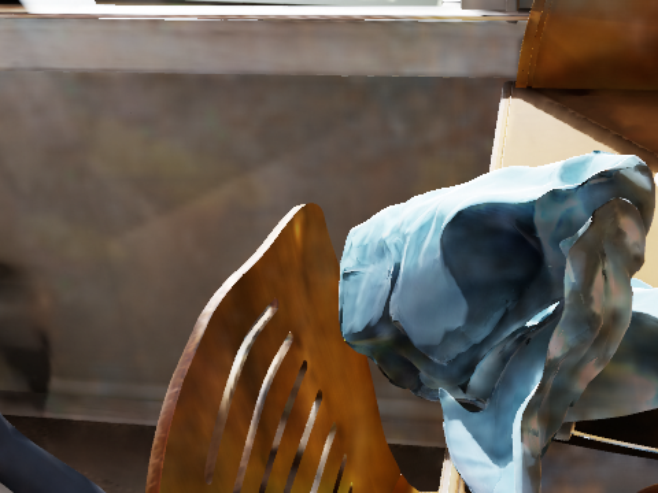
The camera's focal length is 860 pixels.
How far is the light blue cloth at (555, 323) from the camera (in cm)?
58.9
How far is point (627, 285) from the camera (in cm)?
52.7
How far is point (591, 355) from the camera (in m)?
0.516
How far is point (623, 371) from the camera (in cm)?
58.2
